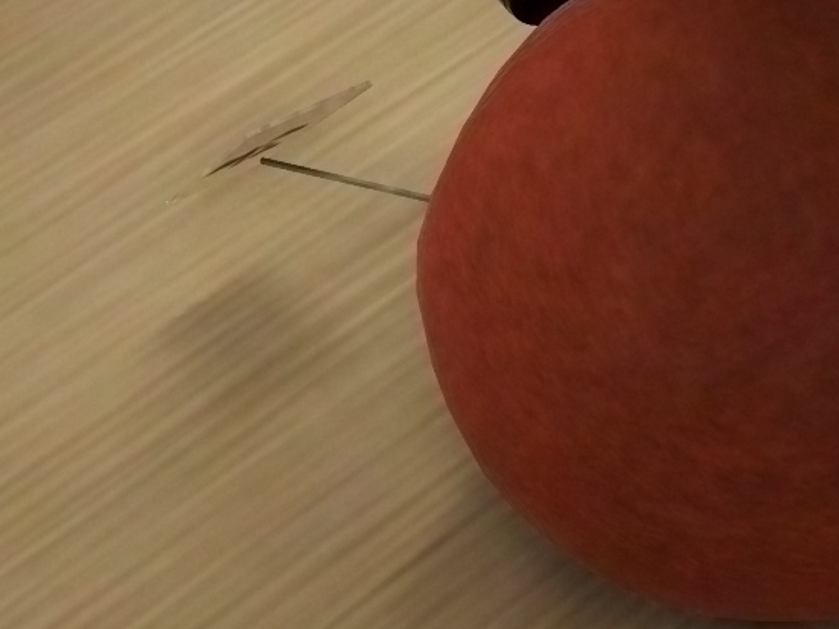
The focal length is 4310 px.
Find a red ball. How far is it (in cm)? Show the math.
Pixel: (643, 224)
Endpoints: (560, 6), (833, 619)
Apparent span = √((833 - 560)² + (619 - 6)²) = 671 px
Physical span ≈ 6.5 cm
Depth = focal length · physical span / apparent span = 4310 · 6.5 / 671 = 41.8 cm
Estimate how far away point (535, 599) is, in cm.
45.0
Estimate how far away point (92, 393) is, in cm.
47.6
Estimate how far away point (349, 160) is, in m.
0.51
